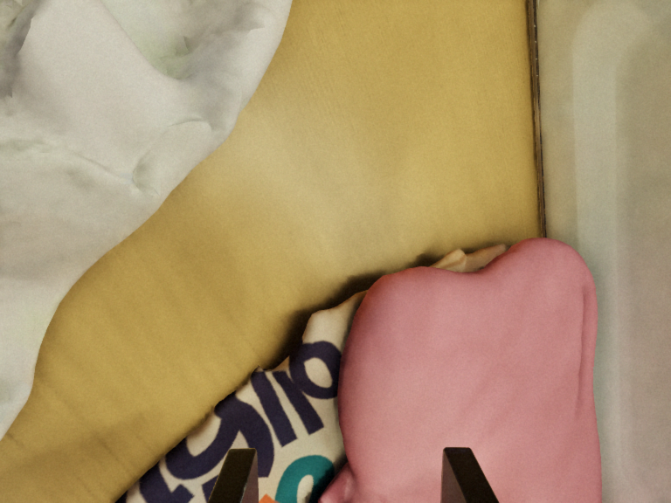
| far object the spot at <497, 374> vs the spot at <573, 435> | spot at <573, 435> |
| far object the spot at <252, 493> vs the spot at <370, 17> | spot at <370, 17> |
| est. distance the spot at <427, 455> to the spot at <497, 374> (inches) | 2.0 |
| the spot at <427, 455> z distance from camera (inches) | 7.2 |
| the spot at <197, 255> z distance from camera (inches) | 6.4 |
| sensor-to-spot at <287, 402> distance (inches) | 7.2 |
